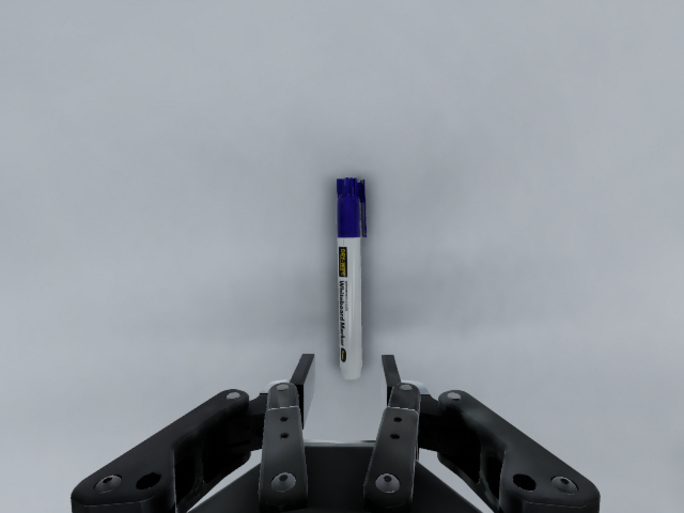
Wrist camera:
- I'd like the distance from the camera to the white marker near (353, 352). I need it in cm. Tell me briefly.
- It's roughly 21.5 cm from the lens.
- please estimate depth for the point at (463, 77)
I need it in cm. Tell me briefly.
- That's 21.1 cm.
- The point at (496, 511) further away than the point at (210, 57)? (yes/no)
- No
- How much distance separates the camera from the point at (669, 255) in cm? Tell me briefly.
- Estimated at 21.4 cm.
- The point at (578, 161) closer than 10 cm to the lens? (yes/no)
- No
- What depth would a depth sensor at the camera report for the point at (203, 187) in cm? Tell me briefly.
- Roughly 22.6 cm from the viewpoint.
- What distance separates the white marker near (353, 352) from the point at (463, 77) in cm? Tell me briefly.
- 19.2 cm
